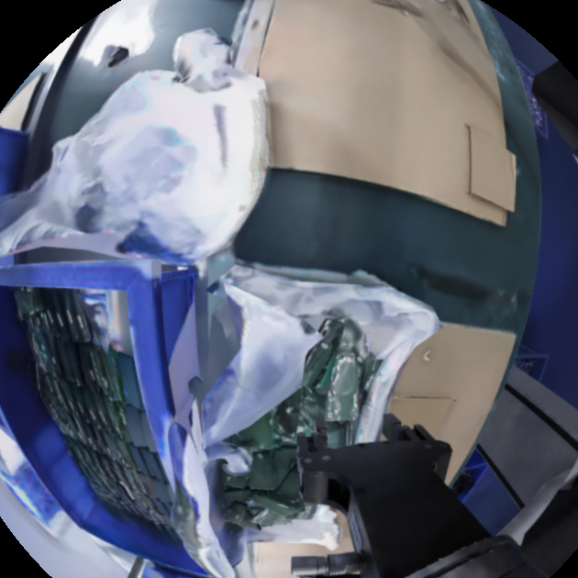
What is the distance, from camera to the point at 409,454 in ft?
0.331

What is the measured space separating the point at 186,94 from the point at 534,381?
3.112 ft

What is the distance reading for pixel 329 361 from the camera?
0.246 metres

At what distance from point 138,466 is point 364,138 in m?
0.571

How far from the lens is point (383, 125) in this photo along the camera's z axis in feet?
0.724

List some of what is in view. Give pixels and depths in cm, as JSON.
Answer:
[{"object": "crumpled white plastic bag", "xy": [156, 152], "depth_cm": 20.6}, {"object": "shiny green rectangular slab", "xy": [341, 394], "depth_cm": 24.0}]

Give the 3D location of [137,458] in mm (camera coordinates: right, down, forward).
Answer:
(-253, 264, 285)

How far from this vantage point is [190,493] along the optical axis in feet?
0.489

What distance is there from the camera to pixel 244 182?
0.215 m

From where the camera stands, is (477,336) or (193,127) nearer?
(193,127)

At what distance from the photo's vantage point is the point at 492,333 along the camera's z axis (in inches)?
10.05

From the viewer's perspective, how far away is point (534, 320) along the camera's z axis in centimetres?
99.9

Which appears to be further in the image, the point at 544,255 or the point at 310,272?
the point at 544,255

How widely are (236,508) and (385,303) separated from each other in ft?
1.239

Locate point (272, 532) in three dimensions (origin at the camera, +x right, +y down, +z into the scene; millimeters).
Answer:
(-43, 485, 329)

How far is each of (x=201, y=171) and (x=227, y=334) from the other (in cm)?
17.0

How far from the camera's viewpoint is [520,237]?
9.32 inches

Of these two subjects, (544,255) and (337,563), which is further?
(544,255)
